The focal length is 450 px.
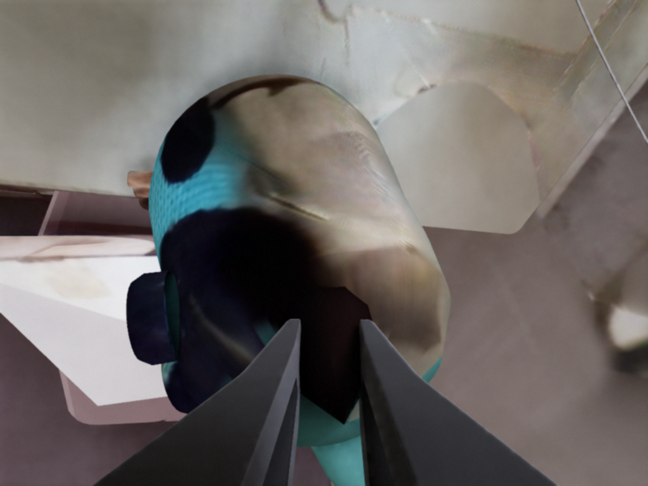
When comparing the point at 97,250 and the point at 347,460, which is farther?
the point at 97,250

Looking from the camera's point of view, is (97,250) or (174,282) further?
(97,250)

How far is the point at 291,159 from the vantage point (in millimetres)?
153

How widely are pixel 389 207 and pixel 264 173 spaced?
0.139 feet

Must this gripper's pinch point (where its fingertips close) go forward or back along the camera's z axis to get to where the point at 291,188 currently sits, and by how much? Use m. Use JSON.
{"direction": "forward", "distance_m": 0.026}

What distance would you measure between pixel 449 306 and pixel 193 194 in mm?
97

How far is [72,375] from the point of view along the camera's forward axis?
1.252 ft

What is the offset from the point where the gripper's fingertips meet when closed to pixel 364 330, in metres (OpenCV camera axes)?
(0.008, -0.005, -0.013)

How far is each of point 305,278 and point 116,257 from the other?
0.217 meters

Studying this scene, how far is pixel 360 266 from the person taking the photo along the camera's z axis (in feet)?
0.417

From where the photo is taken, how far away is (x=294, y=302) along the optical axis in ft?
0.401

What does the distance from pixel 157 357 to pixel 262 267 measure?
0.156 feet

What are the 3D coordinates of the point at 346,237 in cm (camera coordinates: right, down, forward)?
(0.6, -0.2, 13.1)

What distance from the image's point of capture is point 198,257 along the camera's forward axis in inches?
5.55

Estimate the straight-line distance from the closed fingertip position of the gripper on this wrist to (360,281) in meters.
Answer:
0.019

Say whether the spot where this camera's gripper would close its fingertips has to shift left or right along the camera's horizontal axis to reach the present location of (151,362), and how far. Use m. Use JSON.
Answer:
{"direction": "left", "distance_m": 0.056}

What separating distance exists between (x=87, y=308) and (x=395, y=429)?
12.59 inches

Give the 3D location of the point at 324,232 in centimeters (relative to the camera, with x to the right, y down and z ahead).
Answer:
(0.0, -0.3, 13.1)

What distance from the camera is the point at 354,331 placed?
114mm

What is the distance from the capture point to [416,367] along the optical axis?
5.48 inches

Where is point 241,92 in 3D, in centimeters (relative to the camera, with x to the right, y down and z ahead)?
(-3.3, -5.9, 17.8)

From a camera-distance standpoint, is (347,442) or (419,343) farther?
(347,442)

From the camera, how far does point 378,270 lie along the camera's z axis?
12.9 centimetres

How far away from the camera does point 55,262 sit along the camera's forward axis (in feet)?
0.954

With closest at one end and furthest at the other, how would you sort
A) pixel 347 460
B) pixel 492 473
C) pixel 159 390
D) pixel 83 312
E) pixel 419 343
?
1. pixel 492 473
2. pixel 419 343
3. pixel 347 460
4. pixel 83 312
5. pixel 159 390

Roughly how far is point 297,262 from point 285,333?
0.028 meters

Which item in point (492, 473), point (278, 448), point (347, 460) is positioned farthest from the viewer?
point (347, 460)
